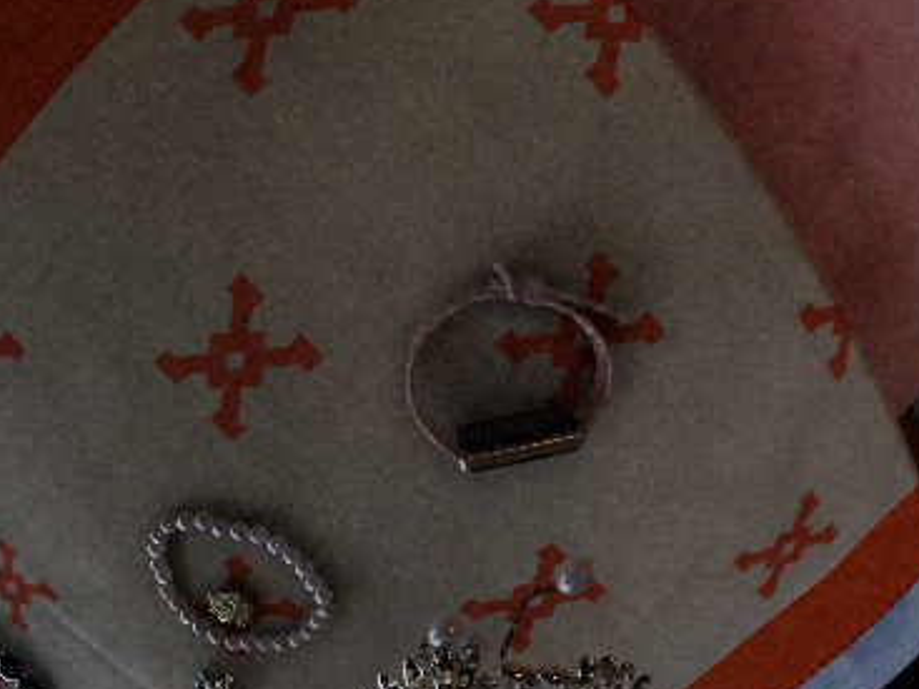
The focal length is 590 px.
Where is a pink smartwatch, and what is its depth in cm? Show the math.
Location: (567, 434)
Endpoints: (469, 473), (545, 283)
Size in pixels = √((545 − 469)² + (473 − 283)²) = 205 px
Real size ≈ 6.4 cm
Depth = focal length × real size / size in pixels = 590 × 6.4 / 205 = 18.4 cm
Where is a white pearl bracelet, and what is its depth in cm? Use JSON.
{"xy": [201, 522], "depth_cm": 20.0}
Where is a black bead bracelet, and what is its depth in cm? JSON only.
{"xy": [31, 687], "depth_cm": 21.5}
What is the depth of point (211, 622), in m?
0.22
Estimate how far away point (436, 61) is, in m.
0.18
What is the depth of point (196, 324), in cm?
19.2
